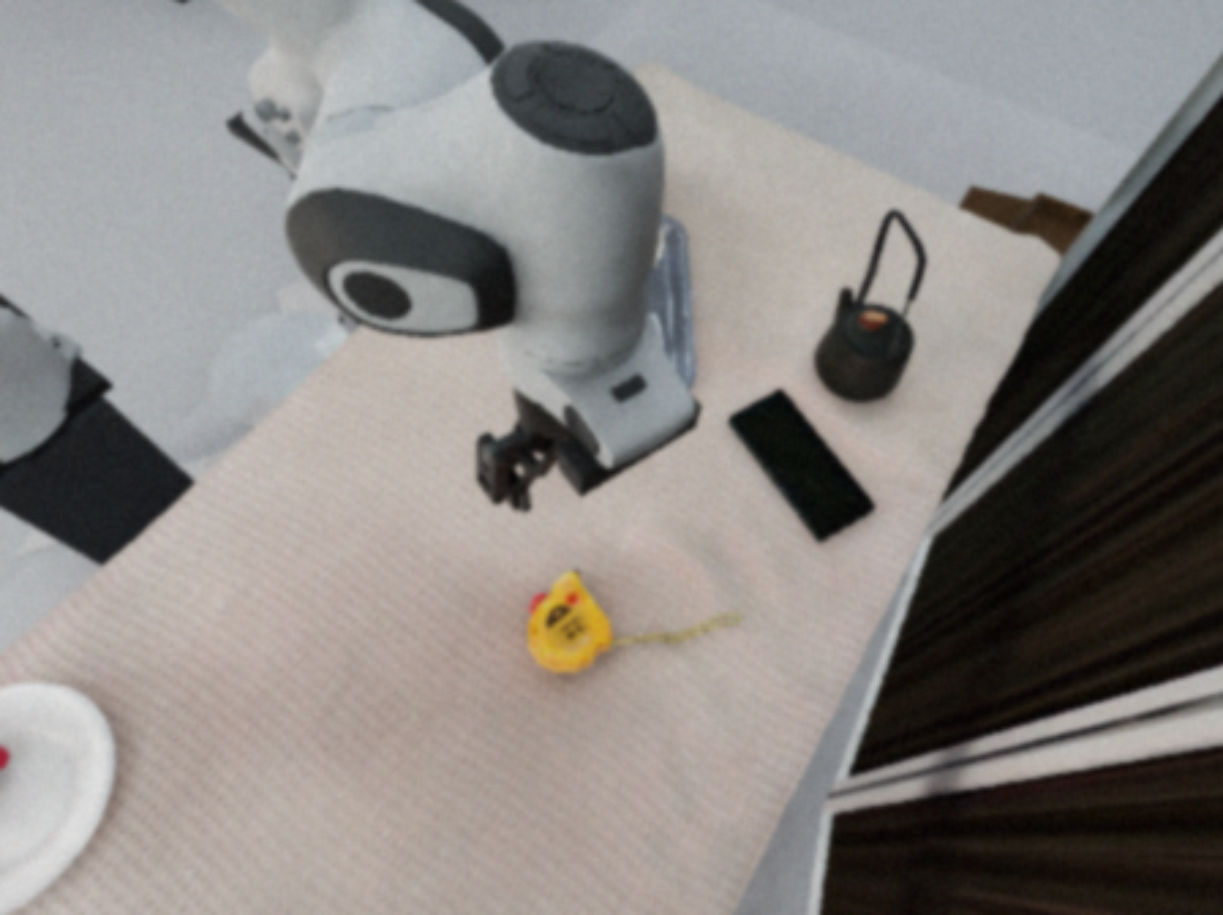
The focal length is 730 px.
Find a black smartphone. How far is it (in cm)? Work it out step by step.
Position in the image: (780, 439)
Edge pixels: (754, 403), (849, 527)
Size in the image = sqrt((849 - 754)^2 + (527 - 403)^2) = 156 px
Real size ≈ 16.0 cm
Distance = focal length * real size / size in the image = 730 * 16.0 / 156 = 74.9 cm
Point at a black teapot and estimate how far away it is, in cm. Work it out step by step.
Position in the image: (840, 377)
Edge pixels: (843, 399), (915, 232)
Size in the image = sqrt((915 - 843)^2 + (399 - 232)^2) = 182 px
Real size ≈ 18.0 cm
Distance = focal length * real size / size in the image = 730 * 18.0 / 182 = 72.2 cm
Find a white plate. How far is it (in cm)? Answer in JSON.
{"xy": [69, 772], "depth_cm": 58.9}
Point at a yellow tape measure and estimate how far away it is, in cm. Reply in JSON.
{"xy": [559, 622], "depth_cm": 62.7}
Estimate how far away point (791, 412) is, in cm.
75.2
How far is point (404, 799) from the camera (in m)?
0.59
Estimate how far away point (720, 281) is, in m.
0.84
